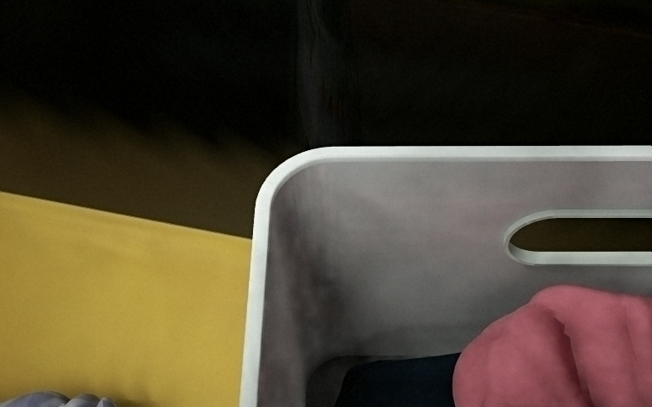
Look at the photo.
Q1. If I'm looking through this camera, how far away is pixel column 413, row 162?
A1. 27.0 cm

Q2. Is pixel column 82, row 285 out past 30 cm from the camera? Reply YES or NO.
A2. YES

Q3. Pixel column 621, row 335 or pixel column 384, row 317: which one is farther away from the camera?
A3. Pixel column 384, row 317

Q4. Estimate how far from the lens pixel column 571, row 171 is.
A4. 27.4 cm

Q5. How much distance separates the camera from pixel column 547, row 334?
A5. 27.9 cm

